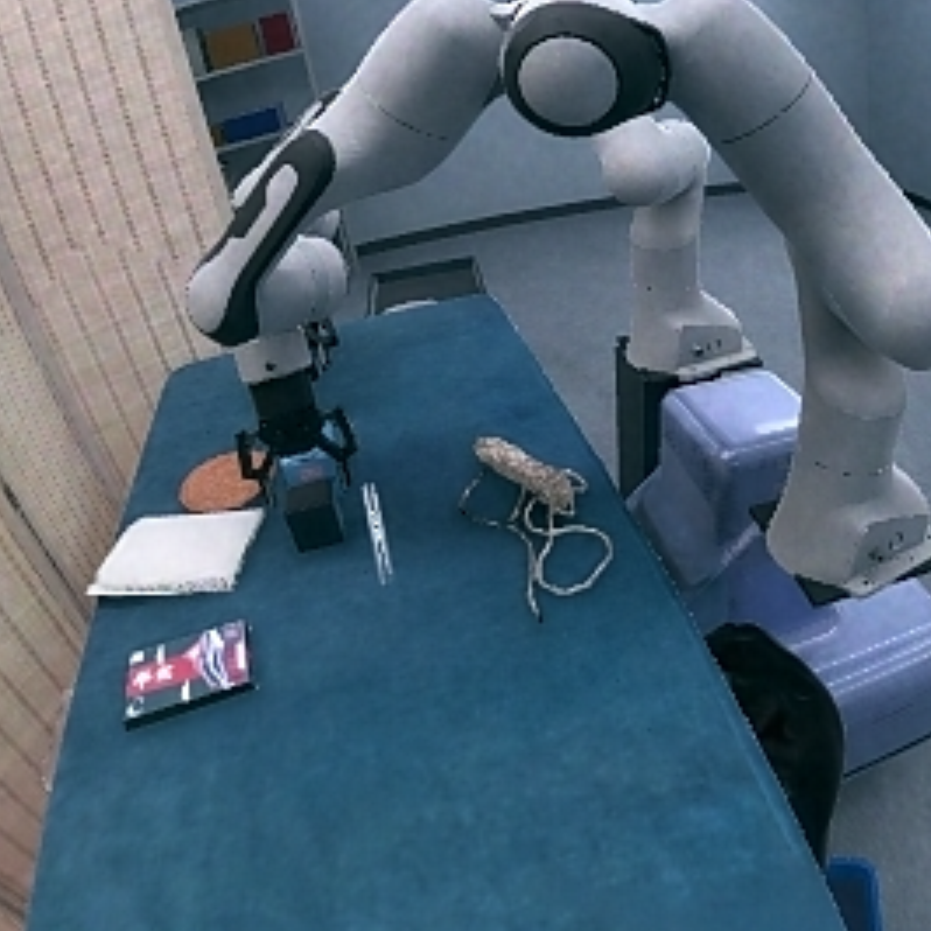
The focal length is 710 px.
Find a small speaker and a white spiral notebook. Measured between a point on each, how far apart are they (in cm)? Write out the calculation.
Small speaker: at (309, 519), depth ≈ 86.6 cm
White spiral notebook: at (176, 547), depth ≈ 93.0 cm
Offset in the image plane ≈ 19.6 cm
Depth offset = 93.0 - 86.6 = 6.4 cm
Straight-line distance = √(offset in the image plane² + depth offset²) = √(19.6² + 6.4²) = 20.6 cm
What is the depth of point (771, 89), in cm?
39.9
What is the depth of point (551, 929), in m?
0.486
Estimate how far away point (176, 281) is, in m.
1.378
